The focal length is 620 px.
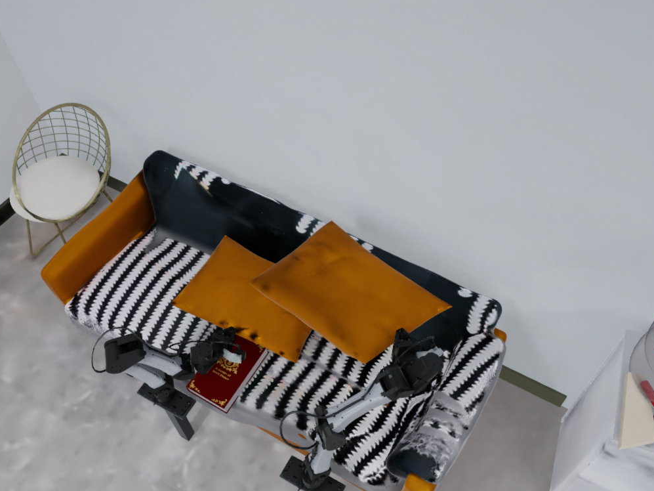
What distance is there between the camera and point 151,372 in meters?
2.056

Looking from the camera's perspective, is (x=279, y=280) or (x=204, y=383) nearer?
(x=279, y=280)

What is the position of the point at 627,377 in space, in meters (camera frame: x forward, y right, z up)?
(1.764, 0.859, -0.376)

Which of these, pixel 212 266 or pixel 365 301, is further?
pixel 212 266

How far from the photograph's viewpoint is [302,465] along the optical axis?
2.004 m

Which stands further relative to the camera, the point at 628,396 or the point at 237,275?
the point at 237,275

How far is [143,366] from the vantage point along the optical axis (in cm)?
202.9

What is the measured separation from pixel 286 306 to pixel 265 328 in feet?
1.054

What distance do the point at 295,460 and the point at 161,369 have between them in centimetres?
54.5

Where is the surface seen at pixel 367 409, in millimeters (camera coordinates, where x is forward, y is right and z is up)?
(1687, 110, -448)

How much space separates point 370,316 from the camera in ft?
6.037

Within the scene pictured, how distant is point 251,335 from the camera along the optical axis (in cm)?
221.9

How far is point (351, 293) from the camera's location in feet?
6.197

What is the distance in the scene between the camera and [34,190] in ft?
9.163

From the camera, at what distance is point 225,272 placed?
2351 millimetres

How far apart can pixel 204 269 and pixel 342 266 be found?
66.7 cm

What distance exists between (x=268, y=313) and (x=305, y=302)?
0.386 metres
